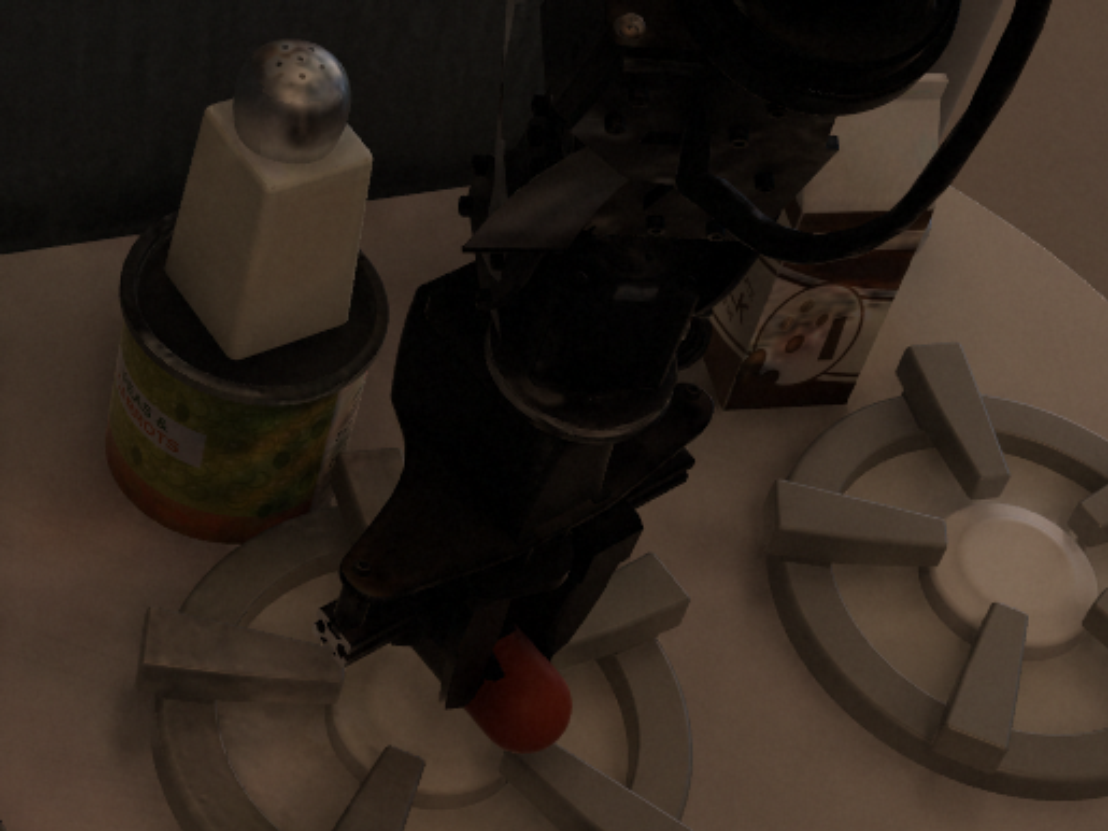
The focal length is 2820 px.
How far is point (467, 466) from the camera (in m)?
0.594
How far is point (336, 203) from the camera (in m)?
0.644
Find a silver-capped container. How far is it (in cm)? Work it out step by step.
Location: (287, 199)
Opposite edges: (185, 186), (363, 214)
Size in the image = √((363 − 185)² + (214 − 186)²) = 180 px
Real size ≈ 4.2 cm
Distance = focal length × real size / size in the image = 2820 × 4.2 / 180 = 65.8 cm
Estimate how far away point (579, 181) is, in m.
0.494
